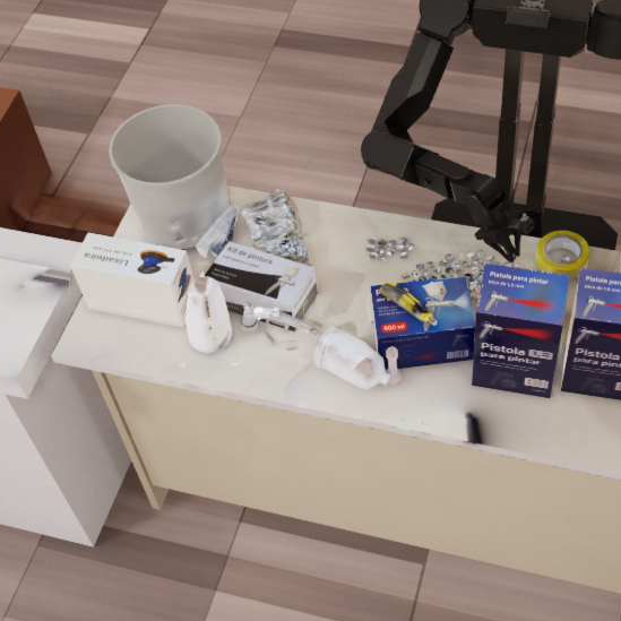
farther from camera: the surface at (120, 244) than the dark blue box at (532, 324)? Yes.
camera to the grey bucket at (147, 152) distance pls Depth: 2.70 meters.
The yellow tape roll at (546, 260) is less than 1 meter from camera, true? No.
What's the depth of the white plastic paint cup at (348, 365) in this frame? Around 2.35 meters.
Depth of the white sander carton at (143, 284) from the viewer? That's 2.44 meters.
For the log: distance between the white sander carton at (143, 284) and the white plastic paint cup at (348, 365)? The distance is about 0.50 meters.
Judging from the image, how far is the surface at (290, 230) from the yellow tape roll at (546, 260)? The distance is about 0.61 meters.
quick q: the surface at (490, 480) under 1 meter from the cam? No.
